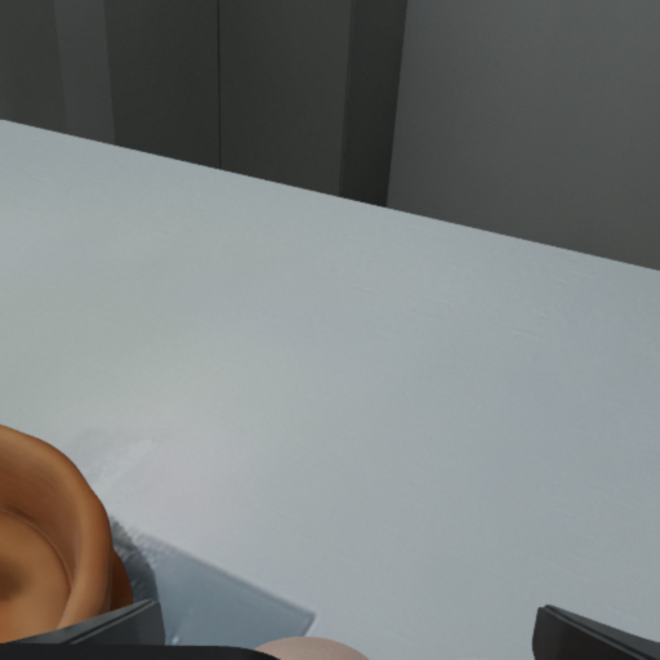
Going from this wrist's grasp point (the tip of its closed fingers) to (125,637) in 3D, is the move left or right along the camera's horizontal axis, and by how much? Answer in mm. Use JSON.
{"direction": "left", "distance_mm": 38}

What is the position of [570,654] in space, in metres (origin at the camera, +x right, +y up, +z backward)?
(0.040, -0.054, -0.130)

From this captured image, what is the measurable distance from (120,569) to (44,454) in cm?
6.9

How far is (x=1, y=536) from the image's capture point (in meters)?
0.395

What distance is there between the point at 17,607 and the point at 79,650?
361mm

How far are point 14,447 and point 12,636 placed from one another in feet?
0.309

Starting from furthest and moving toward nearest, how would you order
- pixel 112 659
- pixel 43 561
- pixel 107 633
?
pixel 43 561, pixel 107 633, pixel 112 659

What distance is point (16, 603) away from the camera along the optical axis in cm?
35.8

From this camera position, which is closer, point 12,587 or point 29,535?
point 12,587

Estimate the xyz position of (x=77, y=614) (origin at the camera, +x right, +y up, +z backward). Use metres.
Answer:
(-0.100, -0.113, -0.309)

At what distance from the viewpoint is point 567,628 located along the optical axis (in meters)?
0.131

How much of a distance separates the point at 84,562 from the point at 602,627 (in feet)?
0.857

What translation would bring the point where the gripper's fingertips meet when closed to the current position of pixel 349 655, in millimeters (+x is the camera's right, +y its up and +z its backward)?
(4, -63, -134)

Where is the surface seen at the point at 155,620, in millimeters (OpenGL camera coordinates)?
(-34, -56, -150)

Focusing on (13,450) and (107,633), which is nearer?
(107,633)

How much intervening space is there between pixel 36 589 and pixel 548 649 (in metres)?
0.293

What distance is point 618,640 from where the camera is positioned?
114 millimetres

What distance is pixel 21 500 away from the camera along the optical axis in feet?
1.332

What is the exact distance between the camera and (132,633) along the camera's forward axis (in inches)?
5.27

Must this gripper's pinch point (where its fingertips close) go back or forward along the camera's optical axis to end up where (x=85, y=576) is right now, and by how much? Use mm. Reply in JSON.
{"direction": "forward", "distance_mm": 171}

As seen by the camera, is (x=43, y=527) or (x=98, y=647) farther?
(x=43, y=527)

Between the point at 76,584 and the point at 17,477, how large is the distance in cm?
9.8

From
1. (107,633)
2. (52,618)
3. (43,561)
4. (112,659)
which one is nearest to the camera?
(112,659)

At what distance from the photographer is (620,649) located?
0.110m

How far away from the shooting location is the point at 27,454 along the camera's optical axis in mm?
393

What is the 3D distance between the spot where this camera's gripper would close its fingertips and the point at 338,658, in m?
0.143

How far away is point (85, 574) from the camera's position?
32.7 centimetres
